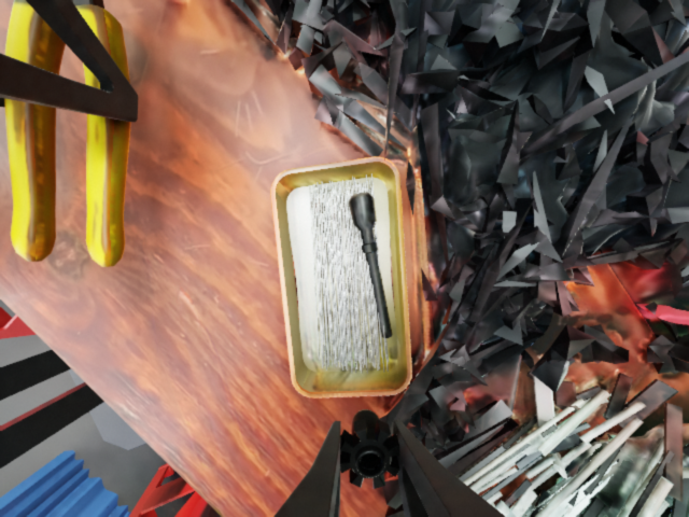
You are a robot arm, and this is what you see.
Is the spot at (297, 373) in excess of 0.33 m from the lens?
no
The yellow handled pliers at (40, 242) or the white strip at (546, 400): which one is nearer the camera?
The yellow handled pliers, it seems.
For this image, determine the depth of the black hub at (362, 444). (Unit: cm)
Somewhere near 8.3 cm.
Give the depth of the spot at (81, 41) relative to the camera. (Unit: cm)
Roughly 7.9 cm from the viewpoint.
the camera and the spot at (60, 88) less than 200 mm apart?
yes
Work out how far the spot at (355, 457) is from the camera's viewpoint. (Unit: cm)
The camera is 8.3 cm from the spot at (355, 457).
